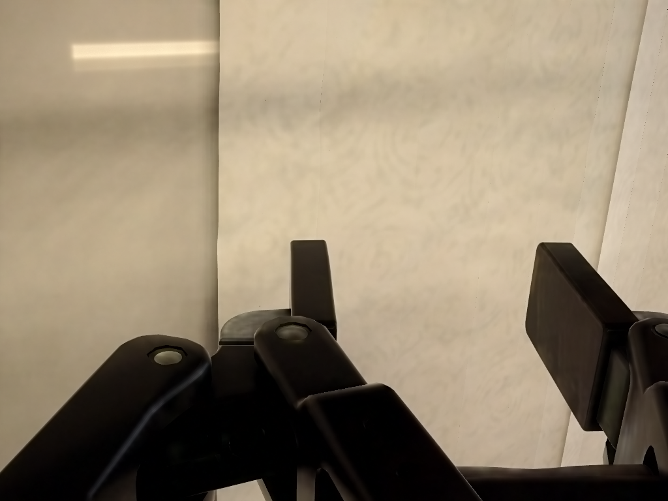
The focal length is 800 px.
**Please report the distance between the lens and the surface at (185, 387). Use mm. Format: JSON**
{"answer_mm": 108}

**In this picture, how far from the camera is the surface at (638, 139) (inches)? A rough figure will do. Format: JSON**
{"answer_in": 13}

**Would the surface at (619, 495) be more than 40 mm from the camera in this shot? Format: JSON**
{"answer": true}

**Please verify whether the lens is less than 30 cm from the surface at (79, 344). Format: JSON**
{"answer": true}

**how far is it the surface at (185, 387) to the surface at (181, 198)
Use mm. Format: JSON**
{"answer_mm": 118}

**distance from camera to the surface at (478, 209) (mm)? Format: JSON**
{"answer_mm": 284}

